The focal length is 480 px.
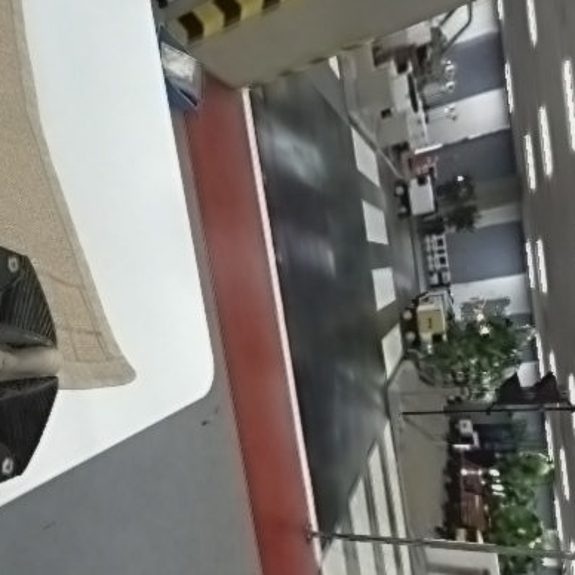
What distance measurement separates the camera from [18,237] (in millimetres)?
237

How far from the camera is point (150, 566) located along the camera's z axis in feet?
4.892

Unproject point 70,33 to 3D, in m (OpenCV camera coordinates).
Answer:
(-0.197, -0.216, 0.415)

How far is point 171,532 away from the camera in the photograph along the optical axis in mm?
1634

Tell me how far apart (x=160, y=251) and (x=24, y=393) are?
35.8 cm

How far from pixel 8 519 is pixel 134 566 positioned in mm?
550

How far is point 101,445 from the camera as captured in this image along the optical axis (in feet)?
1.171

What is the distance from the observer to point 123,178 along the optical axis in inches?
17.75

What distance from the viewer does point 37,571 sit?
1.077m

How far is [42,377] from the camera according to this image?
0.580 ft

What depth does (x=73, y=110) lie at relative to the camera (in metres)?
0.400

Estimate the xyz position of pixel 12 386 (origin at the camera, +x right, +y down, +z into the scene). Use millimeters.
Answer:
(-99, 35, 152)

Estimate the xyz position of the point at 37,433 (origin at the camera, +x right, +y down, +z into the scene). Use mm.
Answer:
(-93, 53, 155)

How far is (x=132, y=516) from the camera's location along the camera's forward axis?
57.27 inches

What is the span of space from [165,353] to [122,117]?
23.4cm
